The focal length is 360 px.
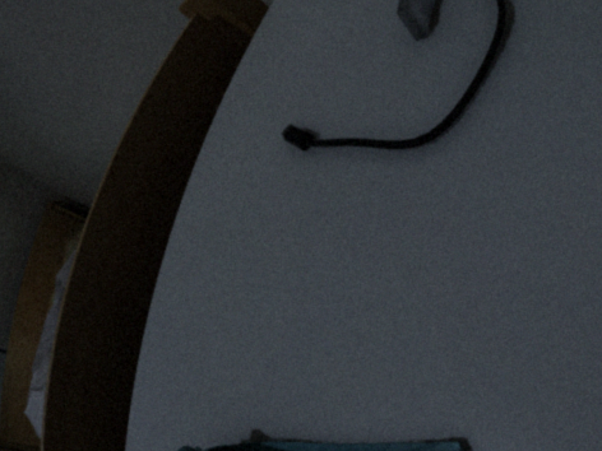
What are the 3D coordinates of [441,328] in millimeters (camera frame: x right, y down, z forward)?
(43, 32, 102)

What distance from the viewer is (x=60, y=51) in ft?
2.284

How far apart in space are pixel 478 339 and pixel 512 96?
0.293ft

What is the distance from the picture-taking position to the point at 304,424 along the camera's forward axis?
12.3 cm

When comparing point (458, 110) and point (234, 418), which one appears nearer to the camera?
point (458, 110)

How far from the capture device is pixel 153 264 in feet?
1.106

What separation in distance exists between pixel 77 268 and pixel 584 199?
35.0 centimetres

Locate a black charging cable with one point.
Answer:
(301,140)

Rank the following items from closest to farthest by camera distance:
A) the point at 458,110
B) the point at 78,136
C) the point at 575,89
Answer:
1. the point at 575,89
2. the point at 458,110
3. the point at 78,136

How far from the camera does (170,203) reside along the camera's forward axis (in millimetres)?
355

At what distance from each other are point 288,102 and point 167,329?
0.168 m

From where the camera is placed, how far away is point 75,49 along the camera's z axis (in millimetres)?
684

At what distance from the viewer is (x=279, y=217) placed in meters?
0.181

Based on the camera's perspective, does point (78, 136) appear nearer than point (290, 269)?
No

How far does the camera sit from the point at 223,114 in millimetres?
298

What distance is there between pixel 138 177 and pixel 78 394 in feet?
0.695

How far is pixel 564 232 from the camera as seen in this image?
0.084 meters

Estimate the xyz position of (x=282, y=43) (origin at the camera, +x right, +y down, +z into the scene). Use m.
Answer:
(-0.020, -0.152, 0.279)
